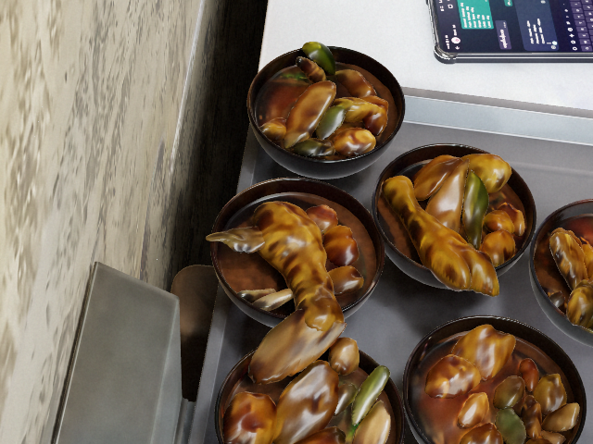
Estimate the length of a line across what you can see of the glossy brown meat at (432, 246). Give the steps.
True size ≈ 2.7 cm
Endpoints: (420, 260), (450, 229)
Apparent size = √((450 - 420)² + (260 - 229)²) = 43 px
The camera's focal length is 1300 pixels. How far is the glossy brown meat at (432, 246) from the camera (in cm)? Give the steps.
Distance = focal length × true size / apparent size = 1300 × 2.7 / 43 = 81.6 cm
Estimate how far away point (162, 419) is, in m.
0.701
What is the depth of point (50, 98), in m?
0.554
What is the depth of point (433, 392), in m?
0.758
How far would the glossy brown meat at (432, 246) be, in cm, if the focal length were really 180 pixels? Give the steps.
Distance = focal length × true size / apparent size = 180 × 2.7 / 43 = 11.3 cm
